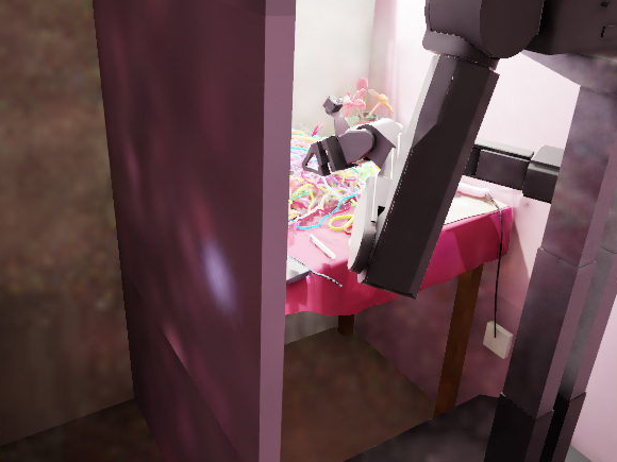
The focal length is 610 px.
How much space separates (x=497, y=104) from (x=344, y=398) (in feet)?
3.34

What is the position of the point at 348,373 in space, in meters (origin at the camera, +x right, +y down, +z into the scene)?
(0.133, 0.476, 2.061)

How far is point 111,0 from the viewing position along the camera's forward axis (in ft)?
4.07

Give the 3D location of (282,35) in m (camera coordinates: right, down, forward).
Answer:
(-0.031, -0.230, 0.720)

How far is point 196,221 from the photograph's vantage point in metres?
1.06

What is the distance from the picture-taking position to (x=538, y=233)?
1472 mm

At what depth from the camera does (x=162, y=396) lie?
156.4cm

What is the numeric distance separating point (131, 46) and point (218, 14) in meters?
0.44

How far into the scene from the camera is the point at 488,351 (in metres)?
1.70

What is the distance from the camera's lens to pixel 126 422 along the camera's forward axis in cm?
182.2

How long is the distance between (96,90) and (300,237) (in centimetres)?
61.3

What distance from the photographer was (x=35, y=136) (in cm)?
142.9

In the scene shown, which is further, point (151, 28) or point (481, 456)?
point (481, 456)

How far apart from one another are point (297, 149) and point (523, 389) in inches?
28.10

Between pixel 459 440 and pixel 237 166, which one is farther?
pixel 459 440

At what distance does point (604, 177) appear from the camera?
2.852 ft

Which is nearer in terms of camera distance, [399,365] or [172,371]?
[172,371]
